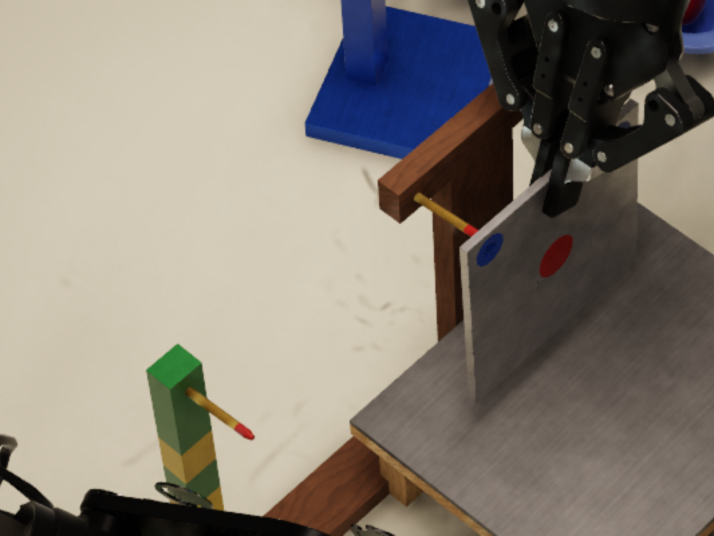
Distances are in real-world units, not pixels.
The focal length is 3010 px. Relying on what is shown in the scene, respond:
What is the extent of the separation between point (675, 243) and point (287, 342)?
8.47 inches

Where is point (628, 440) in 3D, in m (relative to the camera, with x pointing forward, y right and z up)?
(1.485, 0.134, -0.085)

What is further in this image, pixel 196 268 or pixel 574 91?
pixel 196 268

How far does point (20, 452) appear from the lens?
1575 mm

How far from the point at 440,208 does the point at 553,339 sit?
0.144 meters

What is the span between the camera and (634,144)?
1.358m

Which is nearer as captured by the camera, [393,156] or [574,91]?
[574,91]

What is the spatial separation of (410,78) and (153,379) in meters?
0.399

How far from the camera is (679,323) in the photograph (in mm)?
1526

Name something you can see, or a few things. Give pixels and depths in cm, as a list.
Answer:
- silver plate (521, 284): 144.3 cm

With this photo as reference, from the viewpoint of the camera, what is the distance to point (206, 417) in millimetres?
1387

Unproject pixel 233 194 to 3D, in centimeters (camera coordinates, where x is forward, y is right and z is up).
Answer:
(167.1, -6.8, 4.0)

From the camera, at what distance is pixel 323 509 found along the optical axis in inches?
60.26

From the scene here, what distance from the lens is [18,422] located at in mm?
1586

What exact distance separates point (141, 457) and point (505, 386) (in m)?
0.201

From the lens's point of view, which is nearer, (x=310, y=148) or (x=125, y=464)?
(x=125, y=464)

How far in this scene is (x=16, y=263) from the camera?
5.411 feet

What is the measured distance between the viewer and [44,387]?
1.599m
